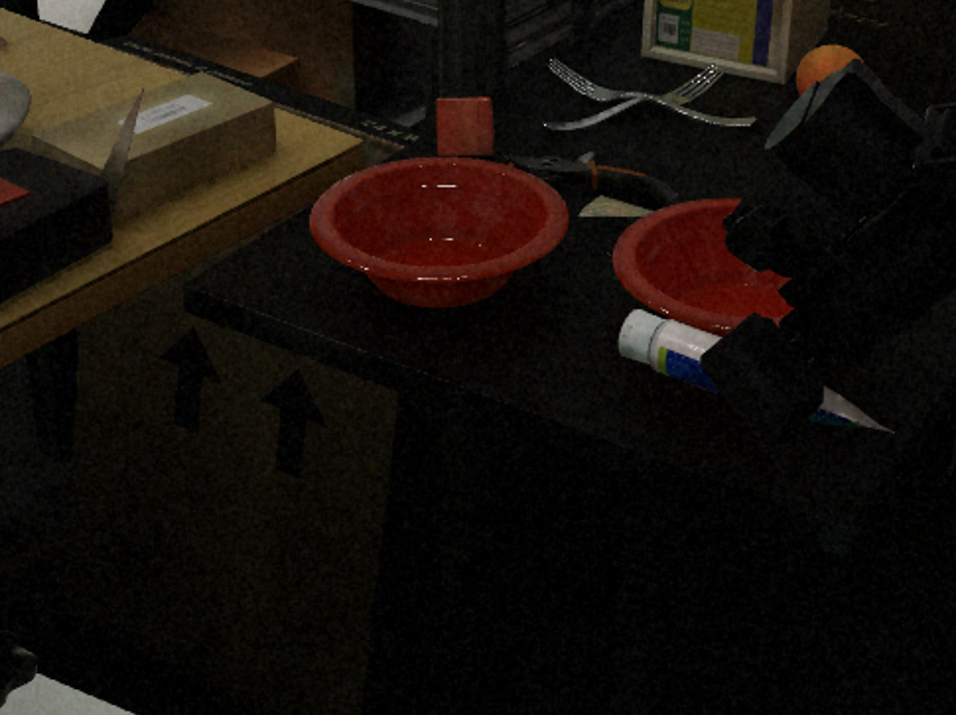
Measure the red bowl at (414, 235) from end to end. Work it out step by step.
Real size ≈ 17.1 cm
Endpoints: (311, 232), (565, 232)
Size in the image = 565 - 311 = 254 px
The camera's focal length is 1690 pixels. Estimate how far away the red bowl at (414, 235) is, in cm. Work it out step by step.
Depth = focal length · real size / size in the image = 1690 · 17.1 / 254 = 113.8 cm
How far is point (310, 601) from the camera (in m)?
1.712
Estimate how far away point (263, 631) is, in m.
1.751
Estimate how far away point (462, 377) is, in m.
1.078
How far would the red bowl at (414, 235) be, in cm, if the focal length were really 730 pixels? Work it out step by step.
Depth = focal length · real size / size in the image = 730 · 17.1 / 254 = 49.1 cm
